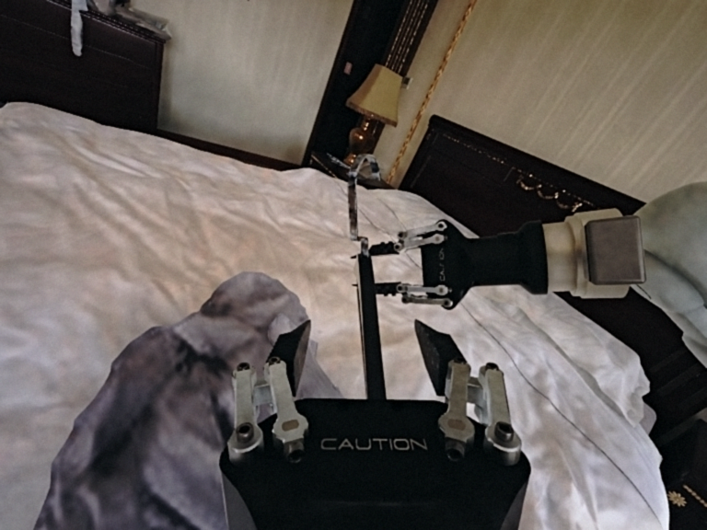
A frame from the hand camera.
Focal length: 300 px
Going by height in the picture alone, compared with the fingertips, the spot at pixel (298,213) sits higher.
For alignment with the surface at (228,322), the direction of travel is left.
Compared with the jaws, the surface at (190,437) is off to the left.
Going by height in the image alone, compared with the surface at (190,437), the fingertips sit higher.
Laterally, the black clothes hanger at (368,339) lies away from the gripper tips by 0.006 m right.
